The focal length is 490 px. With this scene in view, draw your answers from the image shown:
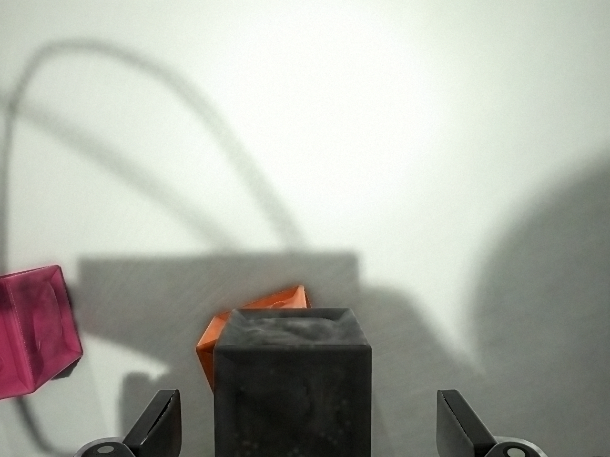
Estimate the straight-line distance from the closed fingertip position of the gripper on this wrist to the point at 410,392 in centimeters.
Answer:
12.3

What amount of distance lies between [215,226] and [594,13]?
23.7 centimetres

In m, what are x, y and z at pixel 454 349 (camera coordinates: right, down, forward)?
(0.085, 0.069, 0.277)

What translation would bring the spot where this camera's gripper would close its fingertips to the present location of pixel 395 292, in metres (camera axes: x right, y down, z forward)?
(0.049, -0.026, 0.098)

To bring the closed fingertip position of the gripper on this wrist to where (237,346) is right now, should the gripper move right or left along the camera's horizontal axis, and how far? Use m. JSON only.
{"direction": "left", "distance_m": 0.024}

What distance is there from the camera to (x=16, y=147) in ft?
0.859

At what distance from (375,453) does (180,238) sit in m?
0.166

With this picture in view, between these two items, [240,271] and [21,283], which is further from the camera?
[240,271]

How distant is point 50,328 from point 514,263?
0.823ft

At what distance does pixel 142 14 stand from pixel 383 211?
0.167 meters

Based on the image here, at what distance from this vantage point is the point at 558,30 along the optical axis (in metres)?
0.263

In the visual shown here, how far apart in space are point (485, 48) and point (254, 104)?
129 millimetres

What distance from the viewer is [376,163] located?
0.267m

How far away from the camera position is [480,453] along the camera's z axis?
124mm

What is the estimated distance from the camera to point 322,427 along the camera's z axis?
0.546ft

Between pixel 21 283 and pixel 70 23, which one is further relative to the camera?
pixel 70 23

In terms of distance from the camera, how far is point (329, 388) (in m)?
0.167

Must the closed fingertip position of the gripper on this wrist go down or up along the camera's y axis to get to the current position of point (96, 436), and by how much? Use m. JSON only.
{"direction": "down", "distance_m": 0.057}

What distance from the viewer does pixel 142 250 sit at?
268mm

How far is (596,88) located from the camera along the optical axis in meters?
0.267

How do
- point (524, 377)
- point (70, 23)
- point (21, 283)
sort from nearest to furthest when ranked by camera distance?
point (21, 283)
point (70, 23)
point (524, 377)

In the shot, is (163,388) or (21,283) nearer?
(21,283)

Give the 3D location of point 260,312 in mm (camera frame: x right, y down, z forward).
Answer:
(-19, 37, 214)

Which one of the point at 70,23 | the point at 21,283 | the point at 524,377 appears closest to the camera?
the point at 21,283

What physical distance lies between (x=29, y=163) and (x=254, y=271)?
0.134 m

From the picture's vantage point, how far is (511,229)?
27.2 centimetres

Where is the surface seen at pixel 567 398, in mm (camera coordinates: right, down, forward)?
(152, 98, 281)
